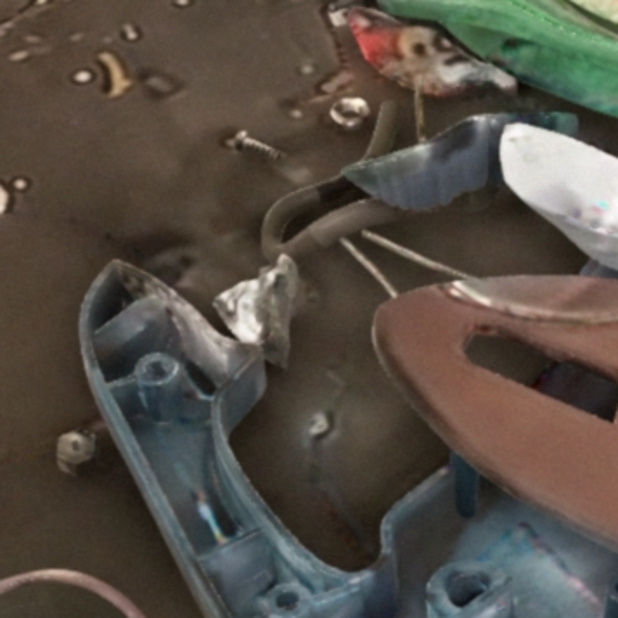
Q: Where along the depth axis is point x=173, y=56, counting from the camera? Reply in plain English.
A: The range from the camera to point x=173, y=56 is 59.5 cm.
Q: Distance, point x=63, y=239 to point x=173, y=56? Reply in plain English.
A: As the crow flies, point x=63, y=239 to point x=173, y=56 is 7.3 cm.
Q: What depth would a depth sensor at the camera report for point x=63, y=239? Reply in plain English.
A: Seen from the camera, point x=63, y=239 lies at a depth of 55.1 cm.
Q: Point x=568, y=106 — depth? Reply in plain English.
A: In this image, the depth of point x=568, y=106 is roughly 57.8 cm.
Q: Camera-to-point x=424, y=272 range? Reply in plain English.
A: The depth at point x=424, y=272 is 54.0 cm.
